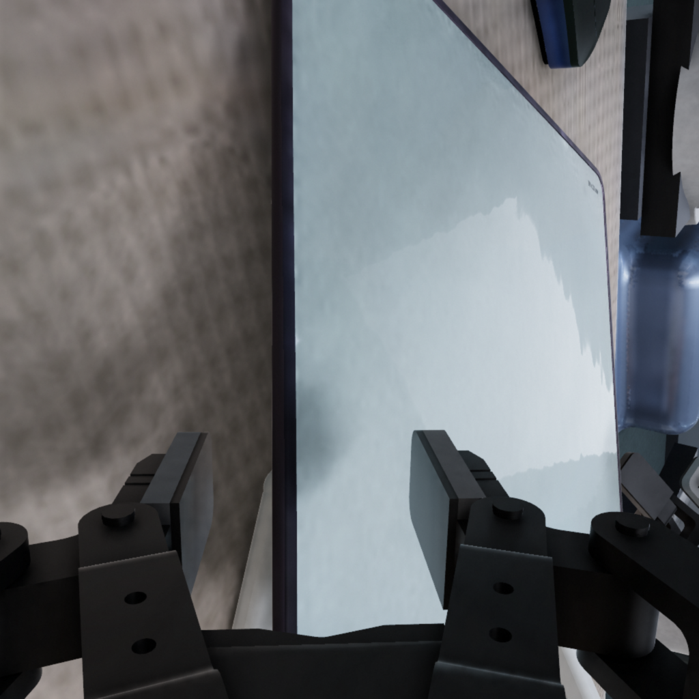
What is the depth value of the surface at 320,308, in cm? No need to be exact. Somewhere near 17 centimetres.
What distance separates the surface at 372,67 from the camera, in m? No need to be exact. Roughly 0.20 metres.
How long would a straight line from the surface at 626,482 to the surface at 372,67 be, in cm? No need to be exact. Just about 30 centimetres.
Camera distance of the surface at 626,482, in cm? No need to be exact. 40 centimetres or so.
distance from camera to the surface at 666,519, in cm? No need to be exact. The surface at 666,519 sits about 41 centimetres away.
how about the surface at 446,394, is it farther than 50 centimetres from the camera No.
